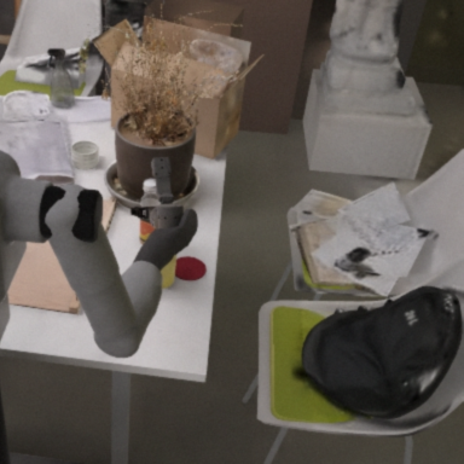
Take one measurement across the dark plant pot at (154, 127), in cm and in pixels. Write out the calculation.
Physical size: about 40.6 cm
Opposite edges: (123, 189), (184, 56)
Size in pixels = sqrt((184 - 123)^2 + (189 - 56)^2) = 146 px
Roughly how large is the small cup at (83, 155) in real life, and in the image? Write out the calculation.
Physical size: about 8.2 cm
Opposite edges: (71, 155), (98, 155)
Size in pixels = 98 - 71 = 27 px
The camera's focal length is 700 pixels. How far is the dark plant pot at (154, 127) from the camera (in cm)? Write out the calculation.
Depth = focal length * physical size / size in pixels = 700 * 40.6 / 146 = 194.7 cm
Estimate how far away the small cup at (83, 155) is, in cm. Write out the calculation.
Depth = focal length * physical size / size in pixels = 700 * 8.2 / 27 = 212.6 cm
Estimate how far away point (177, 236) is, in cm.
146.0
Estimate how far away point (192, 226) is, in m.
1.505
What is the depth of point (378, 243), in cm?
225.8
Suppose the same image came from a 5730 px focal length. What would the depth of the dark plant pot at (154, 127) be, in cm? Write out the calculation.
Depth = focal length * physical size / size in pixels = 5730 * 40.6 / 146 = 1593.4 cm
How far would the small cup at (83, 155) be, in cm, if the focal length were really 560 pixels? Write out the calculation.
Depth = focal length * physical size / size in pixels = 560 * 8.2 / 27 = 170.1 cm
